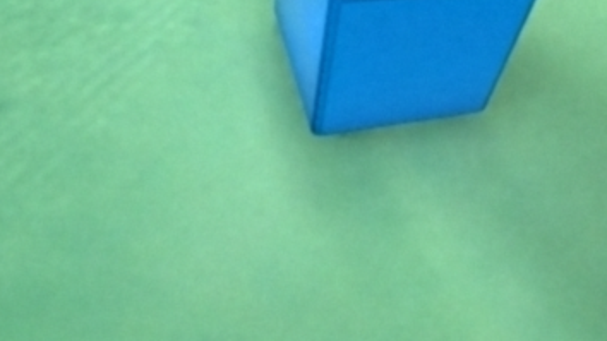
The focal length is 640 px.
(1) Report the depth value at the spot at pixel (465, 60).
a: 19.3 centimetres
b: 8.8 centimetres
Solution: b: 8.8 centimetres
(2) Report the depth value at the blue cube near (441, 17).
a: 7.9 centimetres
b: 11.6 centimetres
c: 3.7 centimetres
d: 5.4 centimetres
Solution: a: 7.9 centimetres
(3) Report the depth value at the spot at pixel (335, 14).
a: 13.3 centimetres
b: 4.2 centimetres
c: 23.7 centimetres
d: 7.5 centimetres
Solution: d: 7.5 centimetres
